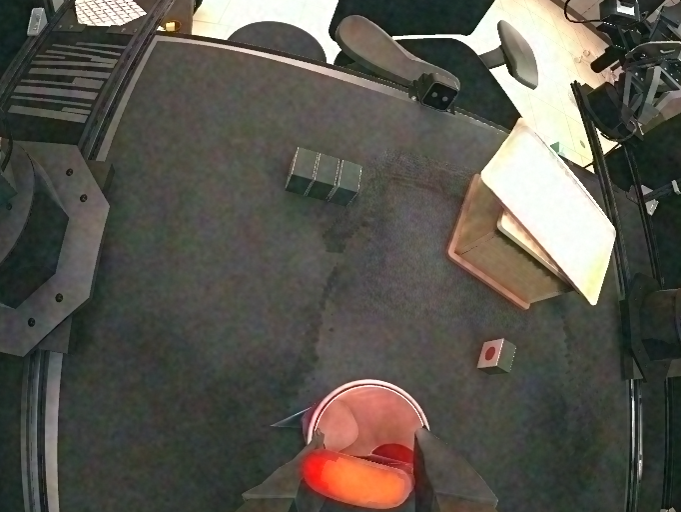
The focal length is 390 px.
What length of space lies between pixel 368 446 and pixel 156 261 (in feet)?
0.895

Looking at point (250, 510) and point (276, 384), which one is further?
point (276, 384)

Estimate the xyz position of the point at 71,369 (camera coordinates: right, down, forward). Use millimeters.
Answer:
(-257, 97, 293)

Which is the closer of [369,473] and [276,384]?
[369,473]

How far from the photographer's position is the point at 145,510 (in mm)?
272

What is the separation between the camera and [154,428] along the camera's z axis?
303 mm

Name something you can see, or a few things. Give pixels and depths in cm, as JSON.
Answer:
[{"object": "wooden box", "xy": [504, 243], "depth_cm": 39.9}, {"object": "grey-green block", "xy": [300, 185], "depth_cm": 40.7}, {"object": "red utensil", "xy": [390, 481], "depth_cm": 5.7}]

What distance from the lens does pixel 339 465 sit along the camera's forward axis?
0.058m

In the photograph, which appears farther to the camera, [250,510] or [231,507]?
[231,507]

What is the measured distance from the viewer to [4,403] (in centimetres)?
25.7

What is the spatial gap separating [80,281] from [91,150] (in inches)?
5.85

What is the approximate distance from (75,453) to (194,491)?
12.1 centimetres

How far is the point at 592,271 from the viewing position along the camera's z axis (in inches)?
15.61

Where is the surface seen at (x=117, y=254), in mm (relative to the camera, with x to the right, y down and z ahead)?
(-222, -6, 342)

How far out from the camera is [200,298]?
0.356 meters

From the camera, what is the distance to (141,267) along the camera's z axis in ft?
1.136

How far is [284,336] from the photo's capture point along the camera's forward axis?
14.61 inches

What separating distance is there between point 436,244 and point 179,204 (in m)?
0.302
